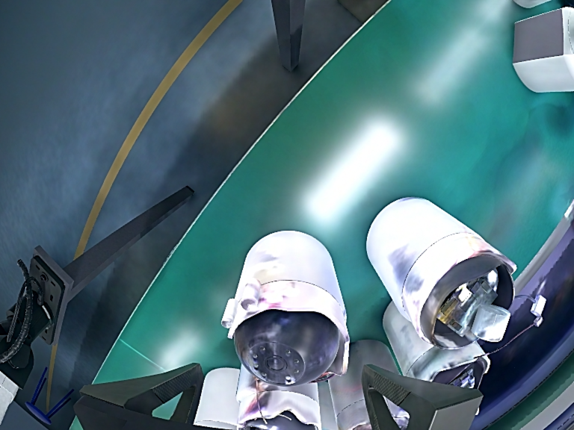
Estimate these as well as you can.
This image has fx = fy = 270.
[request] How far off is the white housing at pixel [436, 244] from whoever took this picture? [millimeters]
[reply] Somewhere near 168 mm.
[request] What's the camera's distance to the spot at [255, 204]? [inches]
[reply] Depth: 10.2 in.
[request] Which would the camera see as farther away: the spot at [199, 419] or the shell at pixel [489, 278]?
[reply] The spot at [199, 419] is further.
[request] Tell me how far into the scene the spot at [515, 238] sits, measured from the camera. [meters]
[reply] Somewhere near 0.268 m.
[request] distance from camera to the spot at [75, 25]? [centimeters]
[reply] That's 77.2 cm.
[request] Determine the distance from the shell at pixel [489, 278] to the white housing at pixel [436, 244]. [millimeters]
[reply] It comes to 52 mm.
